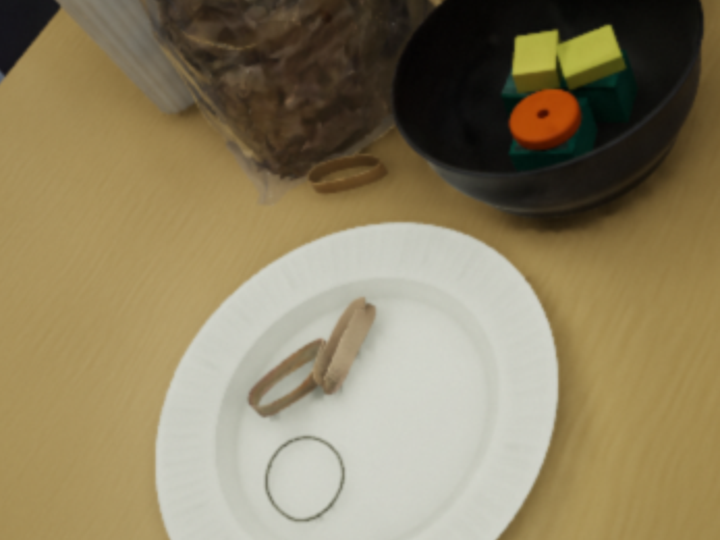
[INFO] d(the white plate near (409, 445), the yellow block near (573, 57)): 9 inches
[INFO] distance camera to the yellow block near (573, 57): 20 inches
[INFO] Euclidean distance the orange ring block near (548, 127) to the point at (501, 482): 7 inches
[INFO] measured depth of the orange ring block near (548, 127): 20 inches
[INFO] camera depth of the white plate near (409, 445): 19 inches
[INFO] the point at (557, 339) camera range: 19 inches
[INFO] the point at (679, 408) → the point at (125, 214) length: 17 inches
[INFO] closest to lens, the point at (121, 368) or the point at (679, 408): the point at (679, 408)
